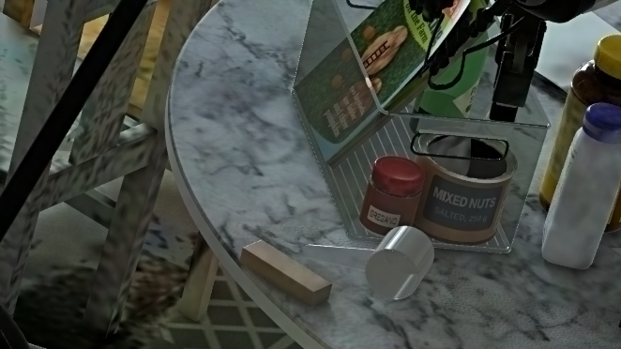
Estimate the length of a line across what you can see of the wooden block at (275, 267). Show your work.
Real size ≈ 8.0 cm
Opposite edges: (244, 247), (326, 299)
Size in the image = sqrt((326 - 244)^2 + (299 - 247)^2) = 97 px
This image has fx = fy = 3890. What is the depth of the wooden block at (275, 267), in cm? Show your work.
Distance from the camera = focal length * real size / size in the image = 3890 * 8.0 / 97 = 320.8 cm
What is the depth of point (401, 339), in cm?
311.3
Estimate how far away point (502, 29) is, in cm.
318.2
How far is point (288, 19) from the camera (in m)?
3.538
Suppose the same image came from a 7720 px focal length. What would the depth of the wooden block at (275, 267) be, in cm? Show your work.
Distance from the camera = focal length * real size / size in the image = 7720 * 8.0 / 97 = 636.7 cm
